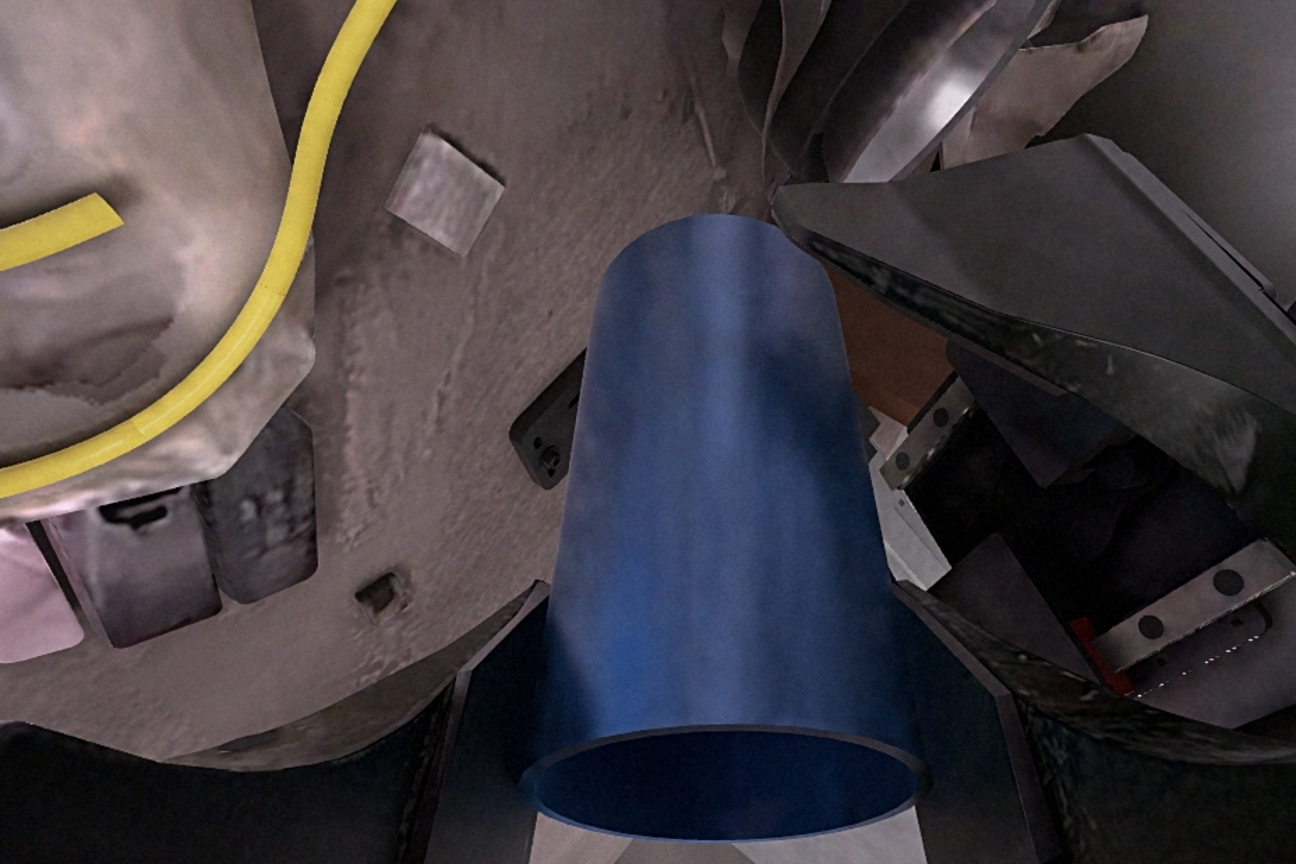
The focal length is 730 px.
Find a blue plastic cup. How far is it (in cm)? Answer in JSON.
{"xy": [684, 592], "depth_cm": 10.7}
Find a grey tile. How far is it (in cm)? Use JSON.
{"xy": [454, 200], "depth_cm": 27.5}
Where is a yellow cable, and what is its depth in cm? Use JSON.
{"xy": [335, 91], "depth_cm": 18.5}
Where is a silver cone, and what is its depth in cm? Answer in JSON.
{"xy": [872, 101], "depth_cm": 32.4}
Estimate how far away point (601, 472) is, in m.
0.131
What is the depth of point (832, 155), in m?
0.358
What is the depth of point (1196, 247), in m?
0.137
